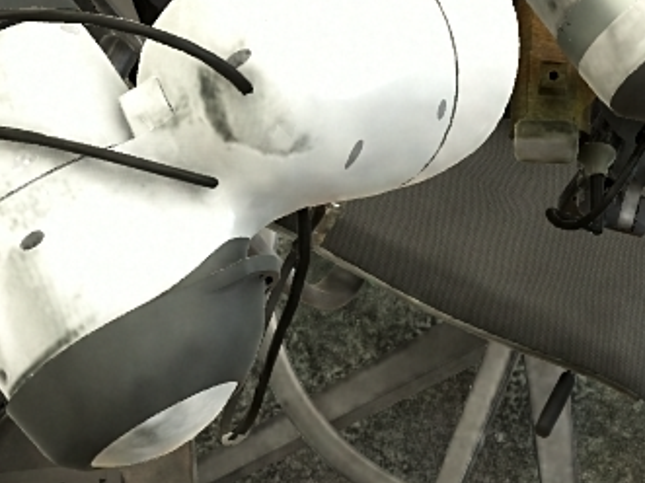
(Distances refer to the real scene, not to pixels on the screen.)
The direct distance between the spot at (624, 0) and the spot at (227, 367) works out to 35.5 centimetres.
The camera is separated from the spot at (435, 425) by 260.6 centimetres.
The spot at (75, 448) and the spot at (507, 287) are 77.6 centimetres apart.
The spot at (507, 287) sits 181.7 centimetres from the camera.
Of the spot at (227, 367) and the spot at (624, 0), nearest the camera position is the spot at (227, 367).
